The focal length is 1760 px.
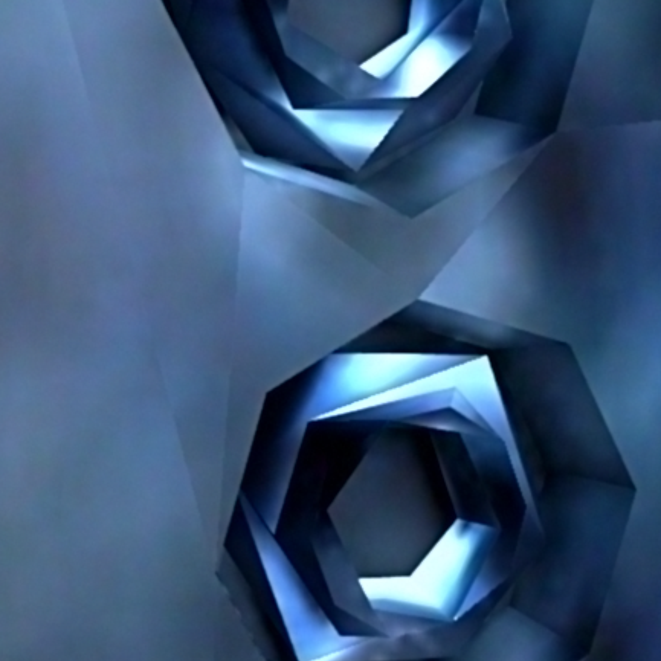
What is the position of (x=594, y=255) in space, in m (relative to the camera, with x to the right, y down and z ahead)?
(0.010, -0.003, 0.065)

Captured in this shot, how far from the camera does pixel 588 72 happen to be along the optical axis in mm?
64

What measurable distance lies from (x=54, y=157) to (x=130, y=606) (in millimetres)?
15

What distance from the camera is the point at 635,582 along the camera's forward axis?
67 mm

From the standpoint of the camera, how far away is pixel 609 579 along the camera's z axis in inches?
2.63

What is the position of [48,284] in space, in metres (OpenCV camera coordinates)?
(-0.009, -0.001, 0.057)

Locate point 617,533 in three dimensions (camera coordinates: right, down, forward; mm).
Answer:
(11, 8, 67)

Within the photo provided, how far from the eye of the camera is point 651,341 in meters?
0.066

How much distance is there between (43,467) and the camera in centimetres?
5.8

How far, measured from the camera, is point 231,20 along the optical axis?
0.204 feet

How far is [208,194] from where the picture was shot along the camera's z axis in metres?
0.059

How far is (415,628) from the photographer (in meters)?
0.065

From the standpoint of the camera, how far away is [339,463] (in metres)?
0.063
